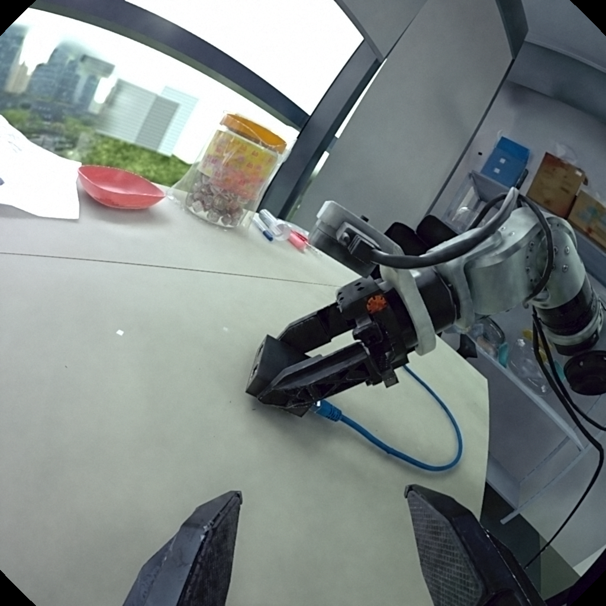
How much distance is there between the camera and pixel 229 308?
0.908ft

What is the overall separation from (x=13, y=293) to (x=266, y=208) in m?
1.22

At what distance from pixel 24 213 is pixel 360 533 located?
0.42 meters

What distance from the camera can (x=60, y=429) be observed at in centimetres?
8.8

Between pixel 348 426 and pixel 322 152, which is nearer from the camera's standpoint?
pixel 348 426

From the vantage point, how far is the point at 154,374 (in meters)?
0.16

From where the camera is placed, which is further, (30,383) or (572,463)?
(572,463)

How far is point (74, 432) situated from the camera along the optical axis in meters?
0.09

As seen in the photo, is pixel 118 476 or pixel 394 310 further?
pixel 394 310

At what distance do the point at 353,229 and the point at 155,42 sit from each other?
3.523 feet

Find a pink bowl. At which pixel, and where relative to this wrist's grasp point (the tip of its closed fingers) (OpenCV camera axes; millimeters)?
(105, 179), offset (-341, -272, 279)

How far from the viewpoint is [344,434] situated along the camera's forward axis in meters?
0.20

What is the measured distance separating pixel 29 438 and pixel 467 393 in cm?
58.6

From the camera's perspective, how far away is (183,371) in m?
0.17

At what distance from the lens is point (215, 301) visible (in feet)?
0.89

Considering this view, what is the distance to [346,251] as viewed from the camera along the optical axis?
0.15m

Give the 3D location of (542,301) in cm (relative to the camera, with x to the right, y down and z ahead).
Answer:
(18.1, -0.1, 15.6)

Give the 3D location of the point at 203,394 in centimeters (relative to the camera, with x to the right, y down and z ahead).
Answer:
(-6.4, 5.9, 16.6)

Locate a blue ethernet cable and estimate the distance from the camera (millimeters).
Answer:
[418,463], 197 millimeters
